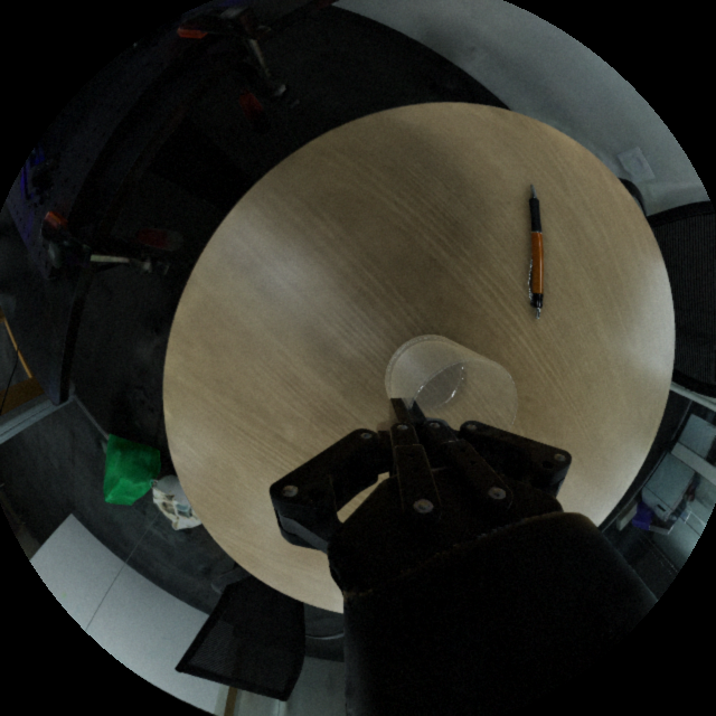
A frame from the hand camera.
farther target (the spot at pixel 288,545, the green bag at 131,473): The green bag at 131,473.
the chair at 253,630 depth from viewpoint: 19.3 inches.
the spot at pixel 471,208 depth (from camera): 8.1 inches.
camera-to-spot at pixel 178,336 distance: 8.8 inches.
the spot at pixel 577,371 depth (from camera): 9.9 inches.
